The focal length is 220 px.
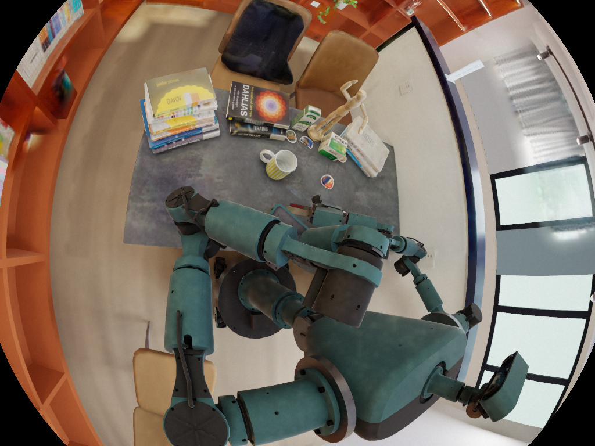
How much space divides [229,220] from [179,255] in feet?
3.935

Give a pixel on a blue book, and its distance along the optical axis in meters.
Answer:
(161,141), 0.560 meters

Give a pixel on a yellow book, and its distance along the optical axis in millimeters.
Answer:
[189,119], 571 millimeters

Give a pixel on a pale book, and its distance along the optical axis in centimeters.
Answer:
(371, 146), 91.0 centimeters

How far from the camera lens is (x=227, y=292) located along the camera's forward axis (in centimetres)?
111.1

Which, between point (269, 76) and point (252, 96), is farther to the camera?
point (269, 76)

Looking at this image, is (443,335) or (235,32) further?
(235,32)

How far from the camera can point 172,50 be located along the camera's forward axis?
4.039 feet

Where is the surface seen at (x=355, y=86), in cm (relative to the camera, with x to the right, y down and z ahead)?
(38.1, -90.1, 123.0)

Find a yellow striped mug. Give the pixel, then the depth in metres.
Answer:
[275,166], 0.687 metres

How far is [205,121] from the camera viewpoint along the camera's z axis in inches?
24.09

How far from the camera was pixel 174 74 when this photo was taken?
512mm

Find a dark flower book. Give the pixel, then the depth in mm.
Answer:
(242, 99), 678 mm

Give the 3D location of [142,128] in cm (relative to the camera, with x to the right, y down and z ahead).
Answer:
(-106.0, -64.8, 115.0)

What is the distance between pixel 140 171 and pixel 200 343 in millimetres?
595

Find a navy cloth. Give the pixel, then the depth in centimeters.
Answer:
[250,42], 83.3 centimeters

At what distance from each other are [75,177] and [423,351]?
1861 mm

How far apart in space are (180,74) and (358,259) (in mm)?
738

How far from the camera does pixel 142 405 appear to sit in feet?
2.142

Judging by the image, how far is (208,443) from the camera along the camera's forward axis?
13.4 cm

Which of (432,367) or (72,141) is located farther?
(72,141)

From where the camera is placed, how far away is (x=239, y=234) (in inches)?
9.86

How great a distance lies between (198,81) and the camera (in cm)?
55.1
